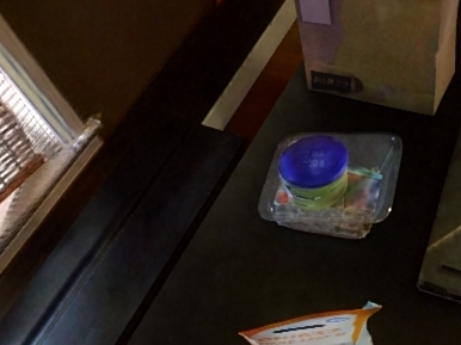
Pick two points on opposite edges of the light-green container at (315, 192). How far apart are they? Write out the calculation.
True size ~ 8.0 cm
Opposite edges: (290, 199), (347, 185)
Size in pixels = sqrt((347 - 290)**2 + (199 - 185)**2) = 59 px
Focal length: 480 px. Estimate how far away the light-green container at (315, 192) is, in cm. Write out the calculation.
Depth = focal length * true size / size in pixels = 480 * 8.0 / 59 = 65.1 cm
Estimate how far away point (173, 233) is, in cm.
112.9
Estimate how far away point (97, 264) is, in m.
1.144
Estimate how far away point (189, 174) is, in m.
1.209
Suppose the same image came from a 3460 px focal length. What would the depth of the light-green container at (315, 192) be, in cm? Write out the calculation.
Depth = focal length * true size / size in pixels = 3460 * 8.0 / 59 = 469.2 cm
